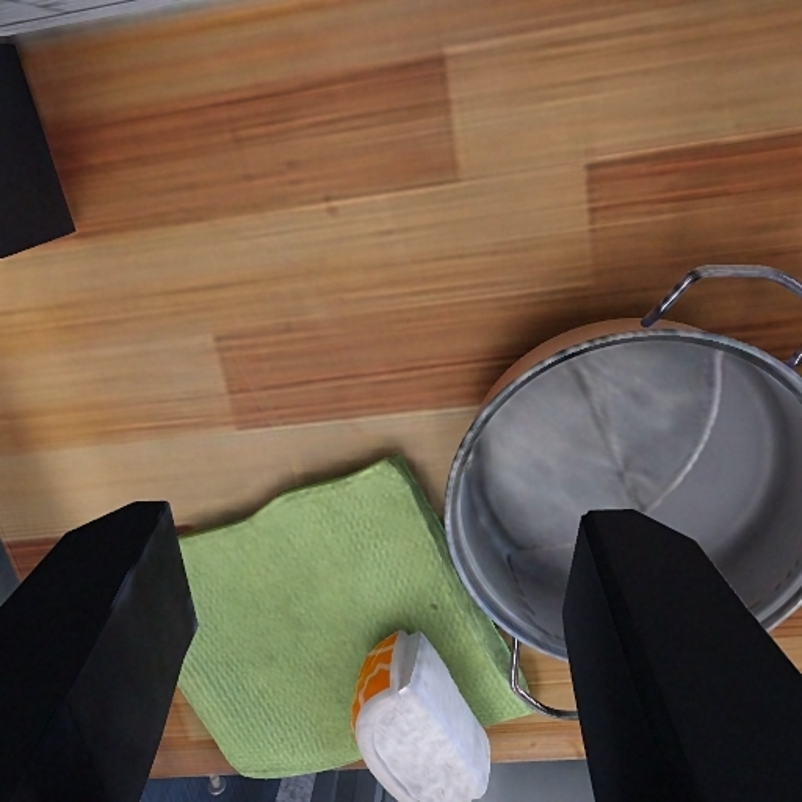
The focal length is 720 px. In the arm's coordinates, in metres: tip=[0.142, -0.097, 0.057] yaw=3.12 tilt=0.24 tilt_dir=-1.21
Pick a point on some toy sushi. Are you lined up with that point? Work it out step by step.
Toy sushi: at (423, 752)
Spot straight below the gripper: (423, 330)
Gap right in the picture ≈ 0.004 m
Gap up in the picture ≈ -0.120 m
Picture right, in the arm's axes = (cos(yaw), sin(yaw)) = (cos(3.12), sin(3.12)) = (-1.000, 0.022)
Picture up, in the arm's axes = (-sin(yaw), cos(yaw)) = (-0.022, -1.000)
Move = gap right × picture right + gap up × picture up = 0.004 × (-1.000, 0.022) + (-0.120) × (-0.022, -1.000) = (-0.001, 0.120) m
Goal = tip + move = (0.142, -0.097) + (-0.001, 0.120) = (0.141, 0.023) m
Distance to move = √((-0.001)² + 0.120²) = 0.120 m
Lined up (within 0.02 m)? 0.120 ≥ 0.02, so no
